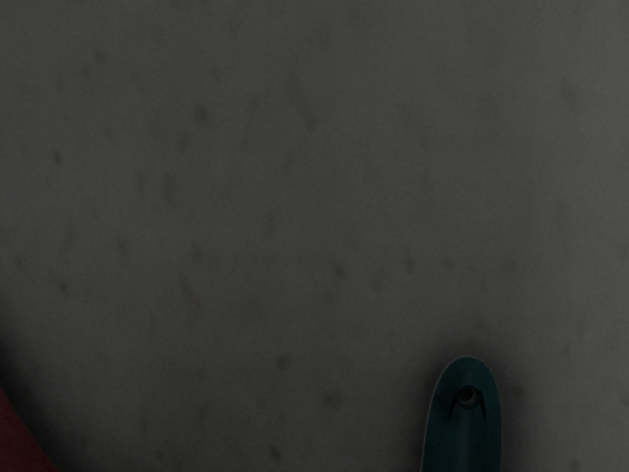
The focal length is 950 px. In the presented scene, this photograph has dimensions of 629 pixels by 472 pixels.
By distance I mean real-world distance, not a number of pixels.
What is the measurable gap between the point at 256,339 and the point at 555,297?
0.221ft

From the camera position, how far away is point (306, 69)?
8.43 inches

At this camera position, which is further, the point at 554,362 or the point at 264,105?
the point at 264,105

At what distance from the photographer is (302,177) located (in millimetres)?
214

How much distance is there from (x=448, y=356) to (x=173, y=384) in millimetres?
65

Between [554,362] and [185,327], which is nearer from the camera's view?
[554,362]

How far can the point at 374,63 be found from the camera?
0.688ft

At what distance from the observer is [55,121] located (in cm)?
23.3

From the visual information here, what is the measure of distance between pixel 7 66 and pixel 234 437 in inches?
4.17

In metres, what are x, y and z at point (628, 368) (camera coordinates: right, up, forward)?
(0.064, -0.027, 0.192)

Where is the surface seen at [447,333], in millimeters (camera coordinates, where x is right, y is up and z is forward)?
(29, -21, 203)

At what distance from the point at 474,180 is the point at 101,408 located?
10.2 cm

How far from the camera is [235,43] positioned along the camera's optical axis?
21.9 cm

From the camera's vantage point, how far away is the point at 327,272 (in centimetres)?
21.2

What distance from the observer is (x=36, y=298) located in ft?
0.77

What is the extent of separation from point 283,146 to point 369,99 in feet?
0.07

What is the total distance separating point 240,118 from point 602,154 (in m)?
0.08

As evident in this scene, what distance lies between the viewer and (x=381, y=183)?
208 mm

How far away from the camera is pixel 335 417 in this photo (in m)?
0.21

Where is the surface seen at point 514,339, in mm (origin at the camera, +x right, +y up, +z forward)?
(42, -22, 199)
